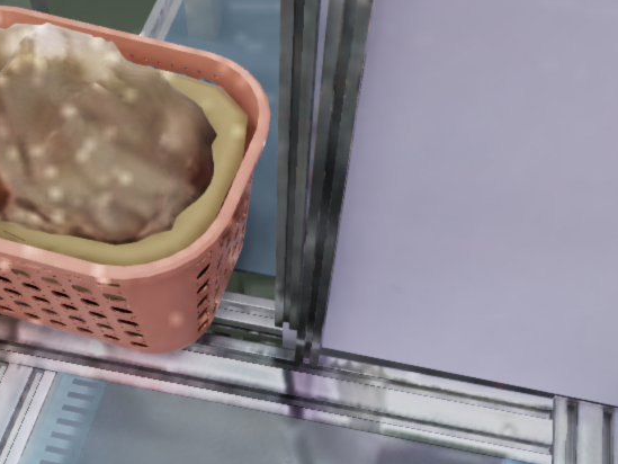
which nearer pixel x=115, y=234 vs pixel x=567, y=458 = pixel x=115, y=234
the basket at x=168, y=315 rearward offset from pixel x=420, y=185 (cm) = 12.1
pixel x=245, y=317 depth (from camera) (cm) = 75.3
